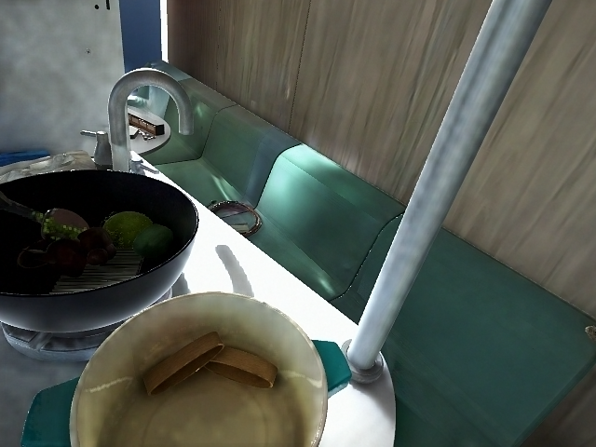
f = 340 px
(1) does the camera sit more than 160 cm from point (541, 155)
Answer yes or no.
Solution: No
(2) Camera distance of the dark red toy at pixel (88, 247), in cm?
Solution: Somewhere near 27.2 cm.
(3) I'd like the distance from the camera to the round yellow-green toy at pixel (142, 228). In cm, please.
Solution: The depth is 31.2 cm.
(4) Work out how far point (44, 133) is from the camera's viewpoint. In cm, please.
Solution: Close to 48.4 cm.
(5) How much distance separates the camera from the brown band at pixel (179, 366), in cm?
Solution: Its depth is about 22.1 cm.
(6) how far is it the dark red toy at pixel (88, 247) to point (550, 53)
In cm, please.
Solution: Roughly 129.7 cm in a straight line.
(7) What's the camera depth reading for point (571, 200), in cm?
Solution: The camera is 104.6 cm from point (571, 200).
